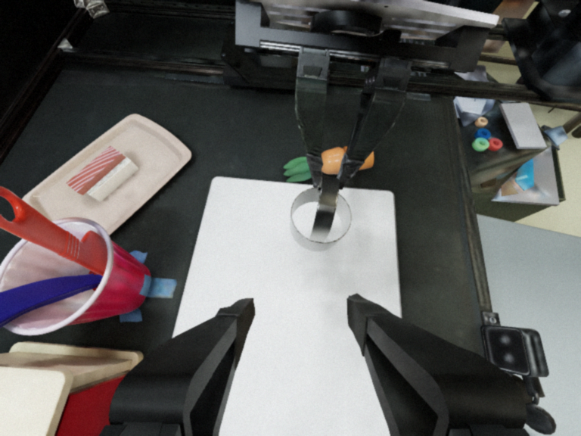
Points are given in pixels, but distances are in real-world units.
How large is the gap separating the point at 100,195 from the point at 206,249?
0.179m

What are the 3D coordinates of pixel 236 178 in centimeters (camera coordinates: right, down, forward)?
(-8.3, -6.1, 37.6)

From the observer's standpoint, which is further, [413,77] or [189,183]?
[413,77]

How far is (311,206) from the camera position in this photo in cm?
35.9

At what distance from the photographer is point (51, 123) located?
0.422 meters

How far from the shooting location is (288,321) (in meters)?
0.300

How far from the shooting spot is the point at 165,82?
462 mm

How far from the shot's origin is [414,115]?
435 millimetres

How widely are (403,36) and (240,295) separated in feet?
0.993

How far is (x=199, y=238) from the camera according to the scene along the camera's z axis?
33.8 cm

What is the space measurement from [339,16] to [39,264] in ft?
1.106

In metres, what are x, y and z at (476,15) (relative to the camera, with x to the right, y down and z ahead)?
(0.101, -0.110, 0.132)

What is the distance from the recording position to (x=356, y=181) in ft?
1.257

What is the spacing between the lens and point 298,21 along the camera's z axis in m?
0.174

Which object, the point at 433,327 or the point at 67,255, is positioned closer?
the point at 67,255

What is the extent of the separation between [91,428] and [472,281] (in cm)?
44.3

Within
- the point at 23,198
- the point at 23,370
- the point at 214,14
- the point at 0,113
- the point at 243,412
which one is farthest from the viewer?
the point at 214,14

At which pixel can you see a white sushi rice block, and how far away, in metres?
(126, 165), 0.361 metres
